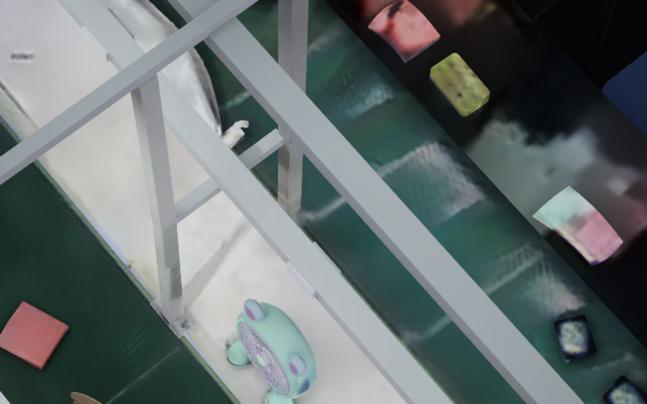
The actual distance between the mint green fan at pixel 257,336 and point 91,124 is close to 0.74 m.
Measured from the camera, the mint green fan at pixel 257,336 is 4.39 m away.
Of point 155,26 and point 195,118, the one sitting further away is point 155,26.
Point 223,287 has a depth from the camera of 4.59 m.
